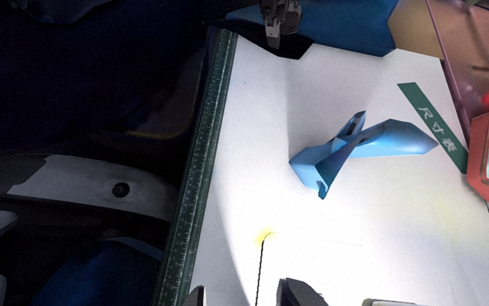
Q: left or right to line up w/ the spot at x=166, y=291?
A: left
Q: What is the up/down distance the TCP must travel in the tool frame to align with the spot at x=331, y=114? A rough figure will do.
A: 3 centimetres up
Q: State whether the spot at x=331, y=114 appears left or right of the gripper.
A: right
Q: Given the wrist camera frame, should the end effector be moved up or down to point directly at the spot at x=166, y=291?
A: down
Q: How far apart sideways are the gripper tips and the spot at x=288, y=268, and in what direction? A rough figure will do.
A: 6 centimetres to the right
Q: distance from camera to the spot at x=331, y=114? A rough figure will do.
A: 36 centimetres
Q: the depth at the spot at x=288, y=268? A rough figure will do.
A: 26 centimetres
